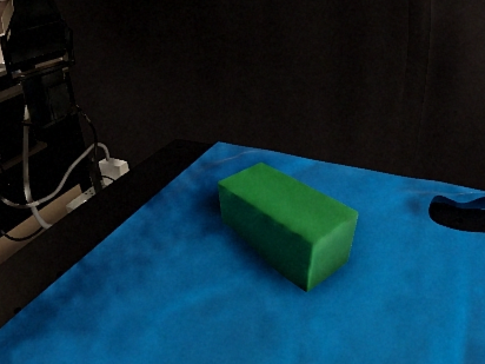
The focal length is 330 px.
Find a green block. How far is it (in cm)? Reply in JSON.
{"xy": [312, 223], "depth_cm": 11.8}
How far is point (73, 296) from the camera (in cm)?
12.7
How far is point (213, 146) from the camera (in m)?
0.253
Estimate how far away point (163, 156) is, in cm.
25.3
